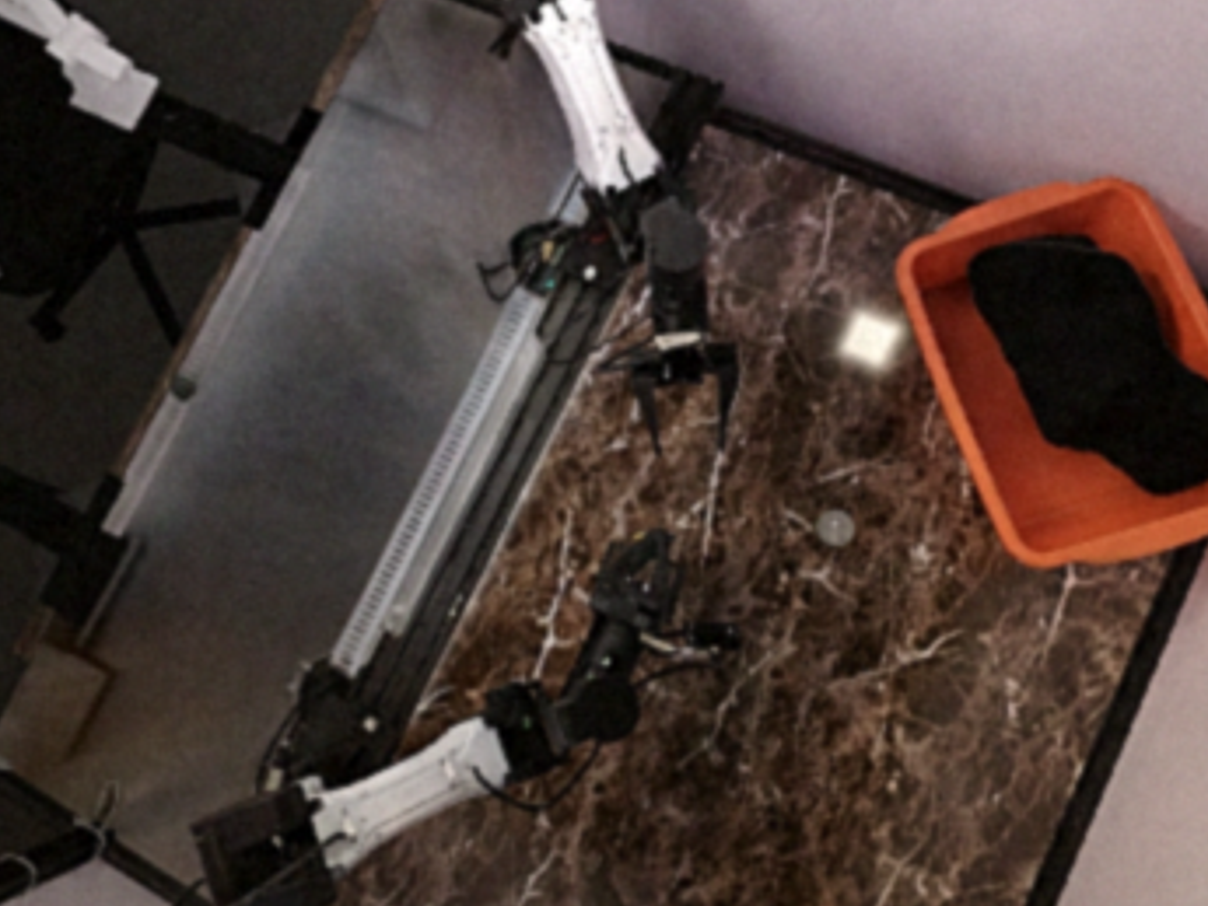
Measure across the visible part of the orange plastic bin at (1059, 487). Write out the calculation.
Physical size ≈ 40.7 cm
Opposite edges: (1007, 196), (1159, 551)
Size in the image = sqrt((1159 - 1007)^2 + (551 - 196)^2) = 386 px
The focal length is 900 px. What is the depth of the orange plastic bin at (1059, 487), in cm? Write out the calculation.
Distance from the camera = focal length * physical size / size in the image = 900 * 40.7 / 386 = 94.9 cm
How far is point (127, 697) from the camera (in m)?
1.164
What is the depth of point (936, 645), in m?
1.033
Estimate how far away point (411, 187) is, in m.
1.222
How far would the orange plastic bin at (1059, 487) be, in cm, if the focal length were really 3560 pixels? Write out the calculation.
Distance from the camera = focal length * physical size / size in the image = 3560 * 40.7 / 386 = 375.4 cm
